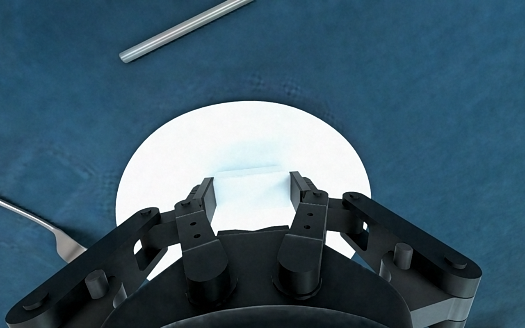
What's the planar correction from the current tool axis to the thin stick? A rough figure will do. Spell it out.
six centimetres to the left; ten centimetres up
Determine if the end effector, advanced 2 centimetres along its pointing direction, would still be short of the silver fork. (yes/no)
no
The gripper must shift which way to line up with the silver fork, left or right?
left
